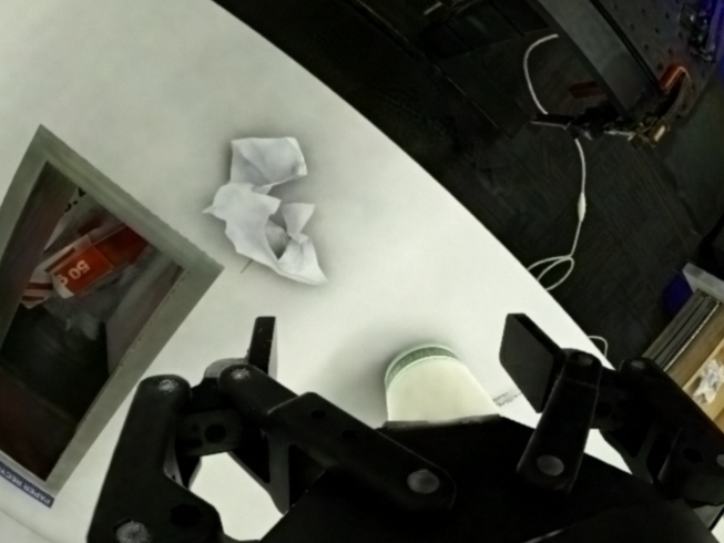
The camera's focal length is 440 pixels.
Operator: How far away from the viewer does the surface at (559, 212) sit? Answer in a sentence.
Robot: I'd estimate 123.4 cm.
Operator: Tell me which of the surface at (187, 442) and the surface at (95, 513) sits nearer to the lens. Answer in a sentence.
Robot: That would be the surface at (95, 513).
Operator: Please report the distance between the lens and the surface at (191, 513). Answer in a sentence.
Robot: It's 6.6 cm away.
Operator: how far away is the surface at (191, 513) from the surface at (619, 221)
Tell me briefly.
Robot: 150.1 cm
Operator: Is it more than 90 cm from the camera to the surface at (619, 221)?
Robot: yes
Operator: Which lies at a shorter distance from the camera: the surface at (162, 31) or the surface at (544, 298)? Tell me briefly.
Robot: The surface at (162, 31), it seems.
